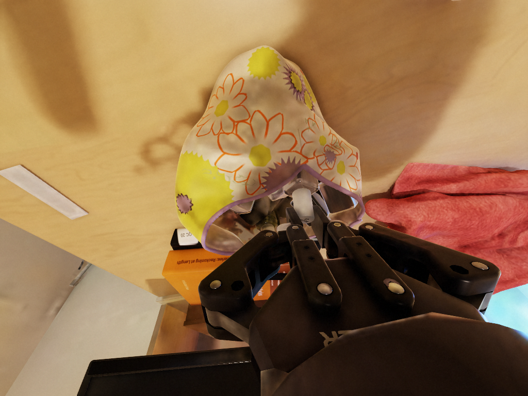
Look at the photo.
Relative to the gripper's fingertips, the flat whitish rectangle seen at 36,186 is positioned 335 millimetres to the left, 5 millimetres up and 85 millimetres forward.
